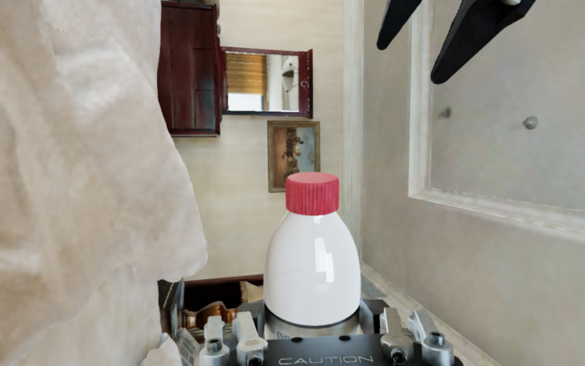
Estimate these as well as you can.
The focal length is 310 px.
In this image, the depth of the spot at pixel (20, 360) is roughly 48.4 cm.
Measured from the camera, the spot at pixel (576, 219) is 158.1 cm away.
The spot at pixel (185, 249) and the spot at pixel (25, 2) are 95.5 cm apart.
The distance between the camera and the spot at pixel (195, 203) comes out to 84.9 cm.
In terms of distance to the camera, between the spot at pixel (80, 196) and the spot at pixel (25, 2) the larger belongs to the spot at pixel (80, 196).
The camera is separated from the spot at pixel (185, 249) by 110.3 cm.
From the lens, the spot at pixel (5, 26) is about 23.6 cm away.
